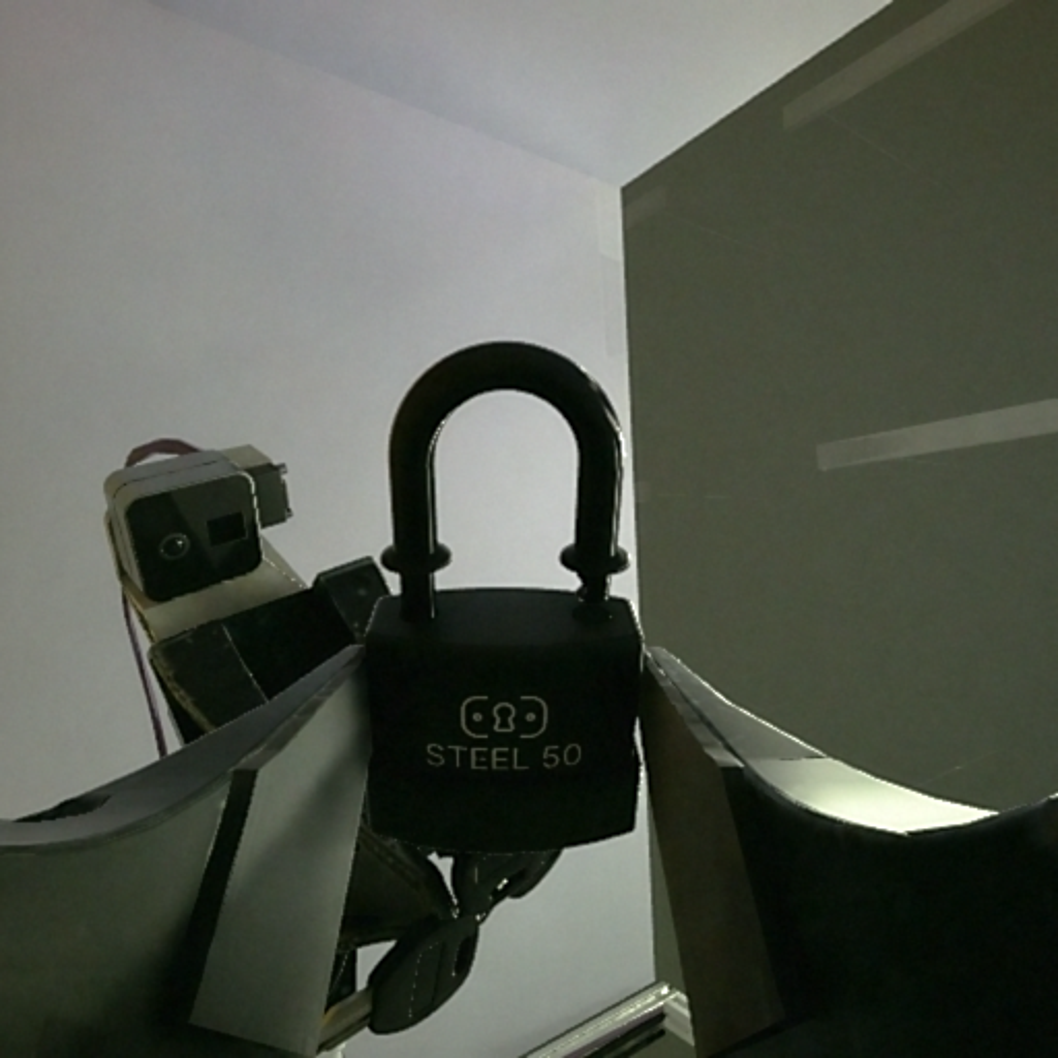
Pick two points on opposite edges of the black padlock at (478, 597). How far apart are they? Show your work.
Actual span ≈ 4.8 cm
Endpoints: (384, 597), (617, 597)
Span in pixels = 617 − 384 = 233 px
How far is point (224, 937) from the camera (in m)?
0.076
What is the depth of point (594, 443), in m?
0.119
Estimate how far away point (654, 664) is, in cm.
13.1
